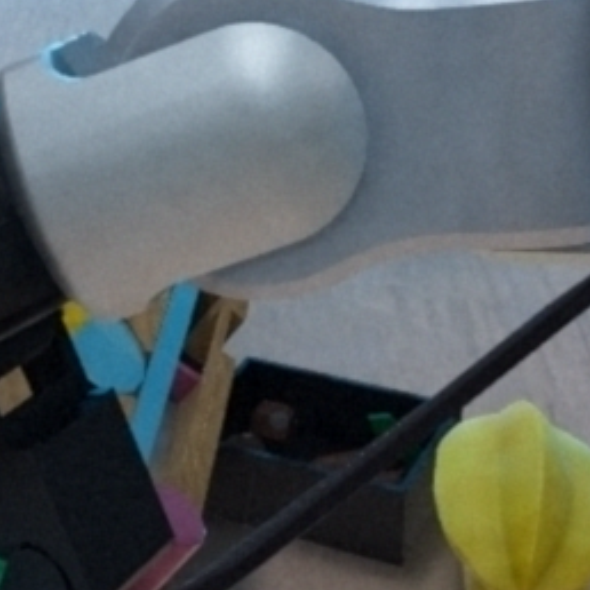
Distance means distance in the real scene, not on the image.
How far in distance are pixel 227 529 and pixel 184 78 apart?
1.059 ft

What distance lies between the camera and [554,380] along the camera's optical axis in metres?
0.621

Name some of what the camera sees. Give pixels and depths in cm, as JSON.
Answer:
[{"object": "yellow starfruit", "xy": [490, 495], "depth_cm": 47.6}]

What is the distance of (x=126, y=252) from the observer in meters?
0.241

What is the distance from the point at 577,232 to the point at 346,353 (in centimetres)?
40.9

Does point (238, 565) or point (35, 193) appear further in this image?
point (35, 193)

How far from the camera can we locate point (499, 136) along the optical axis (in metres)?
0.232

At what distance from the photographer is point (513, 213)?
235mm

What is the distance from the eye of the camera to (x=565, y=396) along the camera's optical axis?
0.610 m

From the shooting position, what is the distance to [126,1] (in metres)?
1.082

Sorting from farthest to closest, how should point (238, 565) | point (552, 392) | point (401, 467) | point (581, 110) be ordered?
1. point (552, 392)
2. point (401, 467)
3. point (581, 110)
4. point (238, 565)

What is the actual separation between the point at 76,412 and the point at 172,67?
7.5cm

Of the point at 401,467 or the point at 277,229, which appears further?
the point at 401,467

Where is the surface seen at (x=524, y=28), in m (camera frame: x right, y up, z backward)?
(0.034, 0.040, -0.227)

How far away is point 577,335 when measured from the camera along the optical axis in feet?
2.147

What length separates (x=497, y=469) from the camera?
0.487 metres

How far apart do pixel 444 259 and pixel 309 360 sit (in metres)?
0.113

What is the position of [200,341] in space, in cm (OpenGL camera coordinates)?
(-3.5, -1.7, -54.4)
